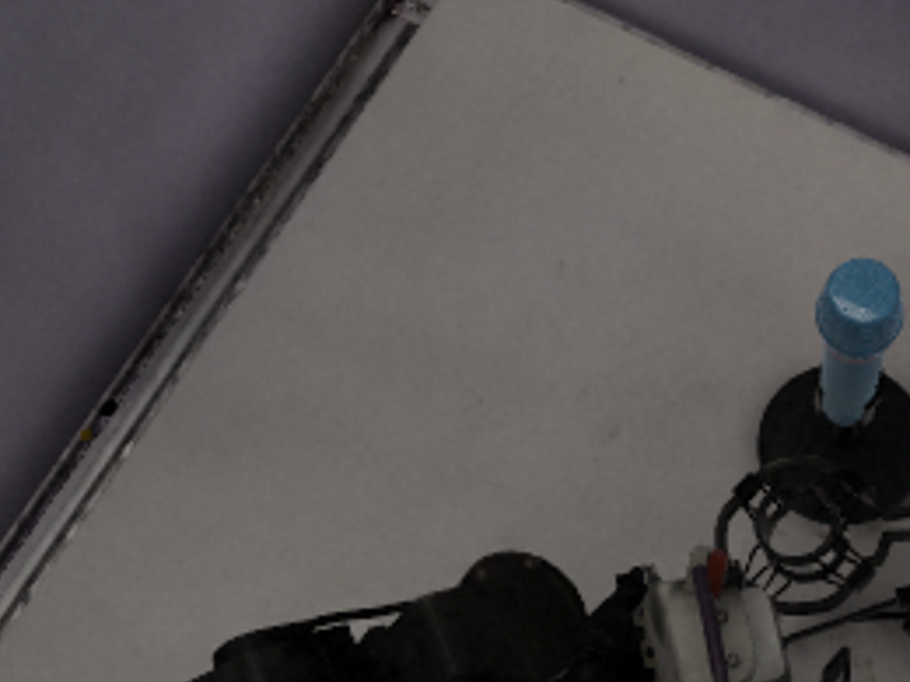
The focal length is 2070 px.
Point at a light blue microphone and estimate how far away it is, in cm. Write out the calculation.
Pixel: (855, 358)
Endpoints: (823, 342), (892, 342)
Span in the image = 892 − 823 = 69 px
Physical span ≈ 3.6 cm
Distance from the camera = focal length × physical span / span in the image = 2070 × 3.6 / 69 = 108.0 cm
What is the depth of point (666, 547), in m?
1.400
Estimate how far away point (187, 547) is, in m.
1.411
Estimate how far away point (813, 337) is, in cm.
145.2
